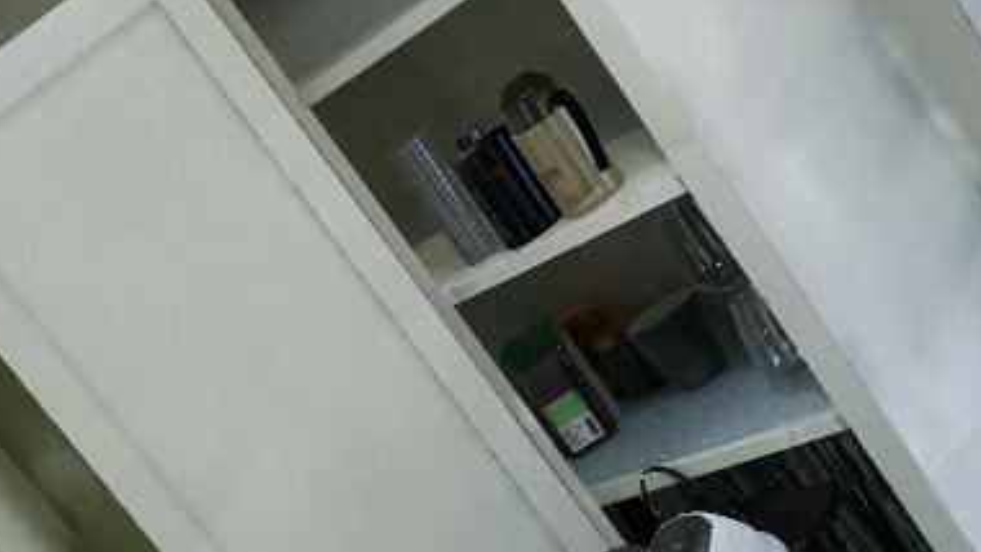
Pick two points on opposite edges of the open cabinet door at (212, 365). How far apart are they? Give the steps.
Actual size ≈ 39.2 cm
Edges: (85, 459), (384, 239)
Size in the image = √((384 − 85)² + (459 − 239)²) = 371 px
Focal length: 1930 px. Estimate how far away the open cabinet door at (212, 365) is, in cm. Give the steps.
Depth = focal length × actual size ÷ size in the image = 1930 × 39.2 ÷ 371 = 203.9 cm
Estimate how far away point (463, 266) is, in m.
2.168
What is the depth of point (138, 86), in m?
1.975
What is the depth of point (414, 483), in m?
2.108
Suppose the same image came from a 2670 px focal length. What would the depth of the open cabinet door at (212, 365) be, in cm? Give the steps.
Depth = focal length × actual size ÷ size in the image = 2670 × 39.2 ÷ 371 = 282.1 cm
